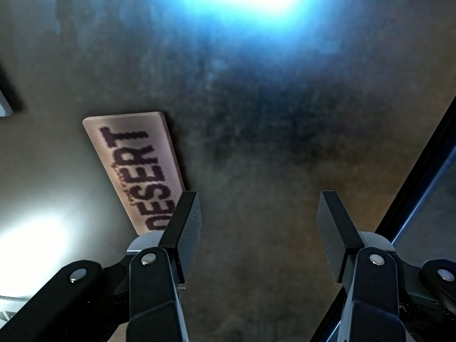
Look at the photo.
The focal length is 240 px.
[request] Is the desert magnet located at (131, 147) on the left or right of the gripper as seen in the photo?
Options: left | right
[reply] left
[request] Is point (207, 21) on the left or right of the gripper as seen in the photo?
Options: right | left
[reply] left
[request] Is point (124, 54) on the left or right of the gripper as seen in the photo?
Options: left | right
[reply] left
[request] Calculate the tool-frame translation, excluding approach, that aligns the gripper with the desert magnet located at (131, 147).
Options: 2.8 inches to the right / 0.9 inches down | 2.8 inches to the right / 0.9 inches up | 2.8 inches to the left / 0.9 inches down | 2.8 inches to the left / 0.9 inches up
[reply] 2.8 inches to the left / 0.9 inches up
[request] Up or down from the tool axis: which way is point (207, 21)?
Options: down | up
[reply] up
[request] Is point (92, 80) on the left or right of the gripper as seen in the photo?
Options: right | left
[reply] left
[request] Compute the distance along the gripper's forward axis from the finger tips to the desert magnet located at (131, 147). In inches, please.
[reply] 0.7 inches
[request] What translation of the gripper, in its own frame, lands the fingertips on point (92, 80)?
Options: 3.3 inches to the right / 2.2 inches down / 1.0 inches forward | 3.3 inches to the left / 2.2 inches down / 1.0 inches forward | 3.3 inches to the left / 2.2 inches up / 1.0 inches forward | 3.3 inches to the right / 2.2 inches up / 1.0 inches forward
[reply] 3.3 inches to the left / 2.2 inches up / 1.0 inches forward
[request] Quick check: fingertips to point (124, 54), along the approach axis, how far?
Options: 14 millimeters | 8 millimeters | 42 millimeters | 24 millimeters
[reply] 24 millimeters
